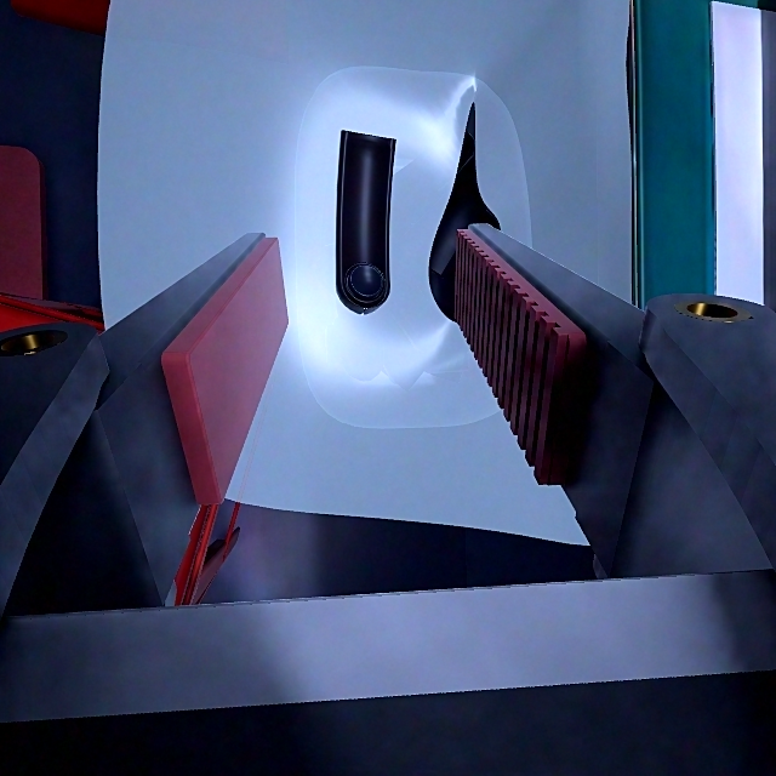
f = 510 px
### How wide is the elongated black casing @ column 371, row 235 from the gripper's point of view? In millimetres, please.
Roughly 26 mm

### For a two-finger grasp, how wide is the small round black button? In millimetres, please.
Roughly 16 mm

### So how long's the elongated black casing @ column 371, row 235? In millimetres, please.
Roughly 81 mm

